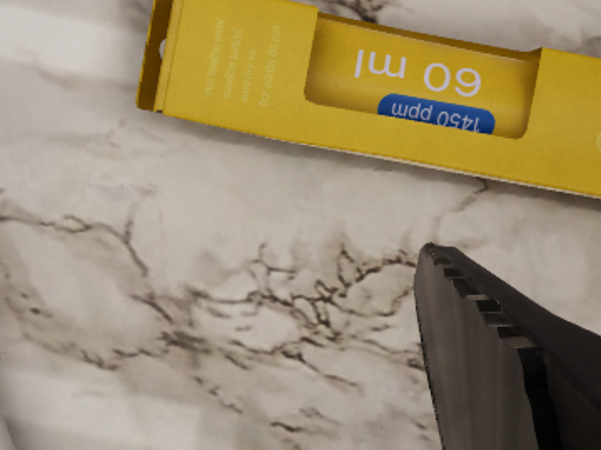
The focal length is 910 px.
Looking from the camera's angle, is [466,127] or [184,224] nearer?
[466,127]

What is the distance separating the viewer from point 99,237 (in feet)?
0.911

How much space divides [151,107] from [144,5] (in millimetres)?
34

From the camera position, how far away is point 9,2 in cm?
27.2

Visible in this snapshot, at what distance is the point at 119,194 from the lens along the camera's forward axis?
0.277 meters

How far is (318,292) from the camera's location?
0.282 meters

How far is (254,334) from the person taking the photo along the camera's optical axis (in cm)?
28.2

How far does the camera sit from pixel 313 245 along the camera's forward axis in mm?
281

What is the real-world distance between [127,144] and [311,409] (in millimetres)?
100

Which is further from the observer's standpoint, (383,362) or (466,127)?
(383,362)

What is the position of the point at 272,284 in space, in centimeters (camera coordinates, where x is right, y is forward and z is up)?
(-0.9, 28.1, -1.8)

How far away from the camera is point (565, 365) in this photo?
0.095 metres

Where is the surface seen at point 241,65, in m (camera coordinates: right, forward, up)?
(-0.016, 0.244, 0.043)

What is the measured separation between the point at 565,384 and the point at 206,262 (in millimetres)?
195

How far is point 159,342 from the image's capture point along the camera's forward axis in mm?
281

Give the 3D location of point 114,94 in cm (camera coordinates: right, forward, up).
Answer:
(-5.7, 27.5, 4.0)

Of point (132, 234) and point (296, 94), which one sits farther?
point (132, 234)

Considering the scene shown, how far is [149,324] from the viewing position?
11.03 inches

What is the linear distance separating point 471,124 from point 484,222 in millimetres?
42

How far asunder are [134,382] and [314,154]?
0.295 feet
